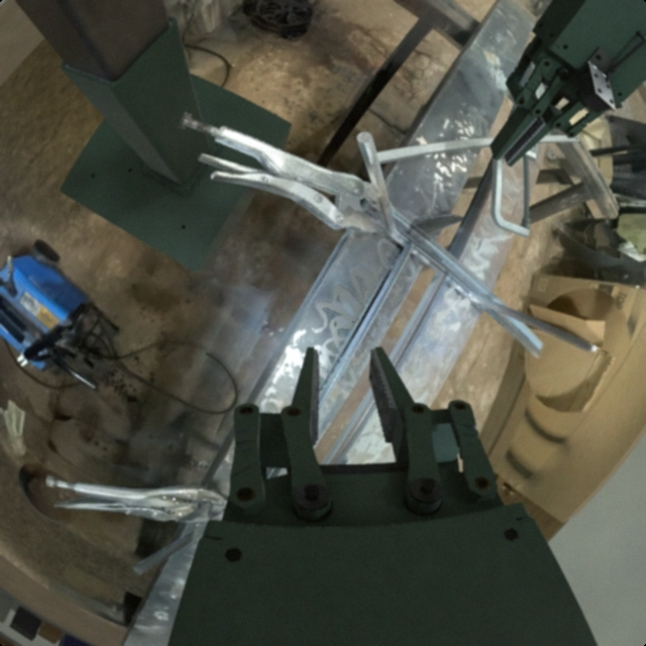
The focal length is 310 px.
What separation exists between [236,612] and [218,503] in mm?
346

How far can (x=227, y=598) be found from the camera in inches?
1.88

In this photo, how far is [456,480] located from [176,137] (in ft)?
2.39

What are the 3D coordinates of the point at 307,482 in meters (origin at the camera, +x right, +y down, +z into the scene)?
(-0.005, 0.050, 0.089)

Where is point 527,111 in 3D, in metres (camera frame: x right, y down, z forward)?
(0.183, -0.189, 0.193)

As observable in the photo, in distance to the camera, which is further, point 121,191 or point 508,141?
point 121,191

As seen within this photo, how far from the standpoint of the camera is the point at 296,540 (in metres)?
0.07

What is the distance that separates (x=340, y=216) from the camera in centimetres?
29.2

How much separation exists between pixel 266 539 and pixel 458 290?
1.228ft

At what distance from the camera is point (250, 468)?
0.09 m

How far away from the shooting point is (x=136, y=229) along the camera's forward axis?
77.6 centimetres

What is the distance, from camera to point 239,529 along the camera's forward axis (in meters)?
0.07

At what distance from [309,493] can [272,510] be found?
0.01 metres

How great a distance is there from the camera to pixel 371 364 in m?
0.20

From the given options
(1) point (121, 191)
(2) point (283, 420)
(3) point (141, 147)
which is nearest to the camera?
(2) point (283, 420)

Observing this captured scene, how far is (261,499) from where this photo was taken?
8.2 centimetres

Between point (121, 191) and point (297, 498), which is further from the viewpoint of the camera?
point (121, 191)
